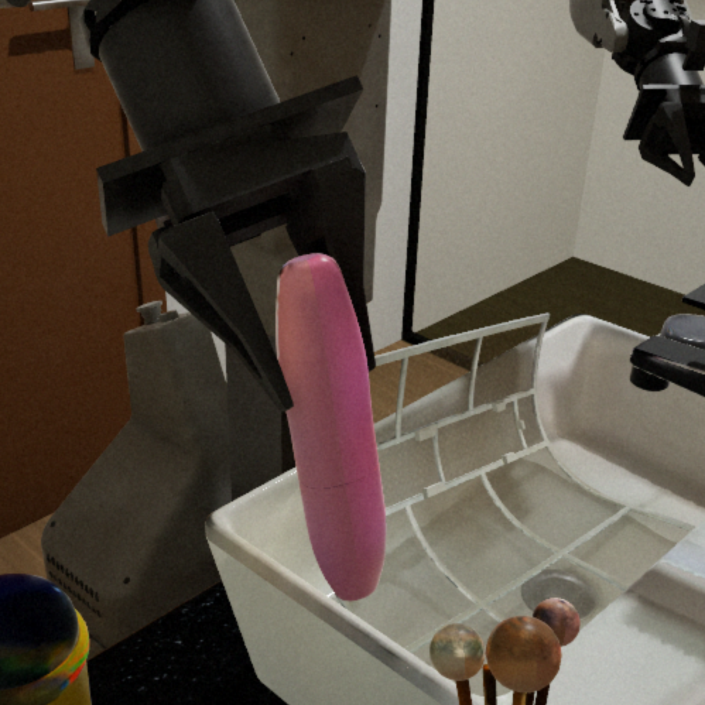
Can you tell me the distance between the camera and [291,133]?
37.8cm

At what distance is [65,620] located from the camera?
0.446 m

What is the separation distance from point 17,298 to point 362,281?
5.205 ft

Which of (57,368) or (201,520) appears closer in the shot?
(201,520)

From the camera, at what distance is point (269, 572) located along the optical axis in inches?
22.12

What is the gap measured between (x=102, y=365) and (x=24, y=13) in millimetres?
703

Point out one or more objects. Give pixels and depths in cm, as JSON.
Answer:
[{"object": "pink toothbrush case", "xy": [320, 424], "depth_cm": 37.5}, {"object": "reed diffuser bottle", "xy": [454, 656], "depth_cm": 31.2}]

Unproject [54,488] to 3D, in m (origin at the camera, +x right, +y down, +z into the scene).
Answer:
(-0.630, 0.287, 2.044)

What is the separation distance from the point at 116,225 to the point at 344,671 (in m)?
0.296

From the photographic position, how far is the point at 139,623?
1373 mm

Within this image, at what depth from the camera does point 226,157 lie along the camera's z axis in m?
0.352

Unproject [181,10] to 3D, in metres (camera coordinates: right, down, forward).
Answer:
(-0.062, -0.124, 0.359)

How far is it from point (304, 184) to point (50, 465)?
177.8 centimetres

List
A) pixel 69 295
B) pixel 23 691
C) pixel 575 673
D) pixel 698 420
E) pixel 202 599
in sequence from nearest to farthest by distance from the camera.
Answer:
pixel 23 691, pixel 575 673, pixel 202 599, pixel 698 420, pixel 69 295

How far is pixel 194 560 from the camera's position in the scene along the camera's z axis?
1.418 m

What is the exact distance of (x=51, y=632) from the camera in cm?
43.7

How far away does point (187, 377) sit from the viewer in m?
1.412

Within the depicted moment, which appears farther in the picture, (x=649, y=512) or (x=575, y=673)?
(x=649, y=512)
